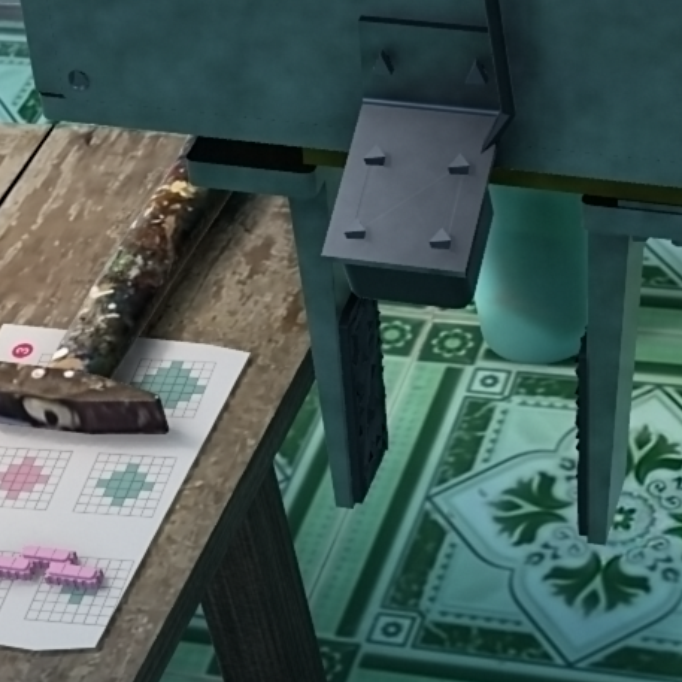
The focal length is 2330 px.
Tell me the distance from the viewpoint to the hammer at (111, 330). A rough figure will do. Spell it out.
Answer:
One hundred centimetres
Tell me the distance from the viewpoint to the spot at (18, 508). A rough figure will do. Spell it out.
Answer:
Ninety-five centimetres
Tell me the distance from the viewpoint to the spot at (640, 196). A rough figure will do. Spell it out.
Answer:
Forty-four centimetres
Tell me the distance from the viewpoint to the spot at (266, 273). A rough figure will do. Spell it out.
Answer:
One hundred four centimetres
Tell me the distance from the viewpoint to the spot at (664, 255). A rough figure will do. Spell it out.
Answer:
One hundred forty-six centimetres
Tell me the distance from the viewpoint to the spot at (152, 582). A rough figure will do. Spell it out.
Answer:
Ninety-one centimetres
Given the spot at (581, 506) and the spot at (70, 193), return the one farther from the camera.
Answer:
The spot at (70, 193)
